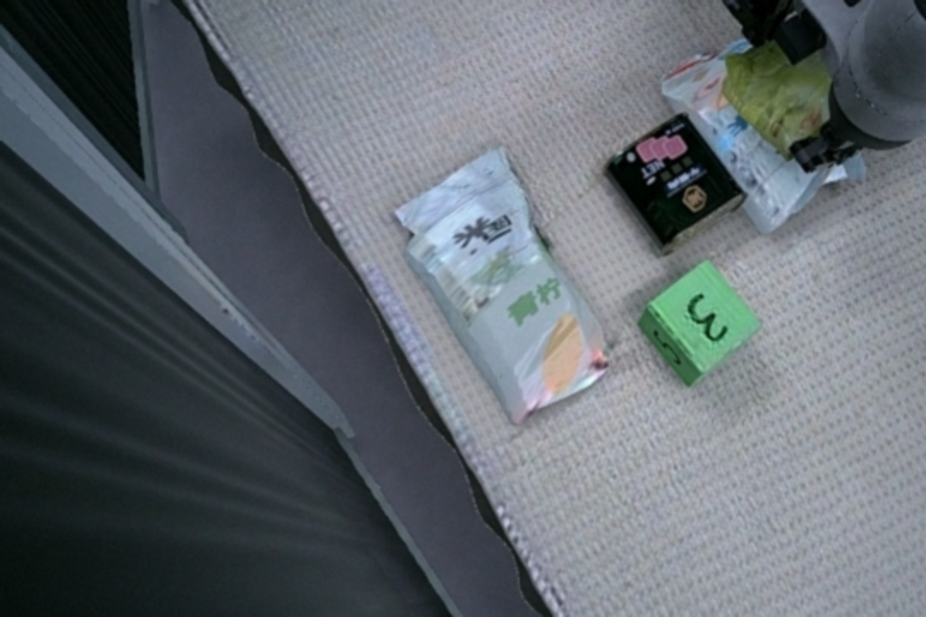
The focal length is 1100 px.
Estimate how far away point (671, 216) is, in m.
0.941
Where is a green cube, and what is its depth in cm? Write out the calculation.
Pixel: (702, 335)
Endpoints: (669, 286), (726, 358)
Span in pixels = sqrt((726 - 669)**2 + (358 - 286)**2) = 92 px
True span ~ 7.5 cm
Depth = focal length * true span / span in pixels = 1100 * 7.5 / 92 = 89.7 cm
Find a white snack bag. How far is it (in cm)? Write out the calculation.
Pixel: (458, 218)
Endpoints: (442, 181), (563, 397)
Span in pixels = sqrt((563 - 442)**2 + (397 - 181)**2) = 248 px
True span ~ 21.6 cm
Depth = focal length * true span / span in pixels = 1100 * 21.6 / 248 = 95.8 cm
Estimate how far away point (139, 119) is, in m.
1.616
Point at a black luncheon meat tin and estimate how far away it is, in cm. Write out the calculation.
Pixel: (700, 196)
Endpoints: (641, 137), (707, 228)
Span in pixels = sqrt((707 - 641)**2 + (228 - 137)**2) = 112 px
True span ~ 10.1 cm
Depth = focal length * true span / span in pixels = 1100 * 10.1 / 112 = 99.2 cm
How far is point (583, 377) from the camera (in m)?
0.941
